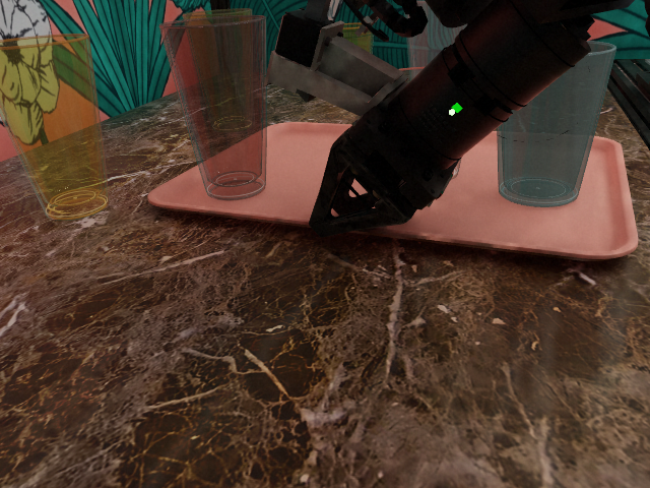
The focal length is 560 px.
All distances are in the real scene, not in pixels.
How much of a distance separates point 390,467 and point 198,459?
79 mm

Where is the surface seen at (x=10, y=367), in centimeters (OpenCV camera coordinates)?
(-16.5, 6.5, 29.2)

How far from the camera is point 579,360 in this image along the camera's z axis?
0.887 ft

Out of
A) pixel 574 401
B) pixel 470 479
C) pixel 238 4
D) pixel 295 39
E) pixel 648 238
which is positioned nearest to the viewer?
pixel 470 479

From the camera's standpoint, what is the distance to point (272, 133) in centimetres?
65.4

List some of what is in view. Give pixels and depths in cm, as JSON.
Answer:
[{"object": "tall yellow glass", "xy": [61, 67], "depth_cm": 41.1}, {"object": "tall transparent glass", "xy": [221, 109], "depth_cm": 43.3}]

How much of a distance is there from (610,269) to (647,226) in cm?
7.9

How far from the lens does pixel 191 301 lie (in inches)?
13.41

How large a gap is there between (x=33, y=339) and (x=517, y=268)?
29.2 centimetres

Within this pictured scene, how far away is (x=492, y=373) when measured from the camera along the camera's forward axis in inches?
10.45

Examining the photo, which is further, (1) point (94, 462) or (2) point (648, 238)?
(2) point (648, 238)

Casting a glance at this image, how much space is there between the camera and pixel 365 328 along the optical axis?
0.30 m

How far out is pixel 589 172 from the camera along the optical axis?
0.49 meters

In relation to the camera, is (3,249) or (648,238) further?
(3,249)

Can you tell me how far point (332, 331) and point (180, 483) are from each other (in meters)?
0.11

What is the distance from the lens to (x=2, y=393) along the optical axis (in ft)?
0.90

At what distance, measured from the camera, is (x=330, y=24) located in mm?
351

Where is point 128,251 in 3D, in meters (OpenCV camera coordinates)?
(-0.144, 0.006, 0.408)
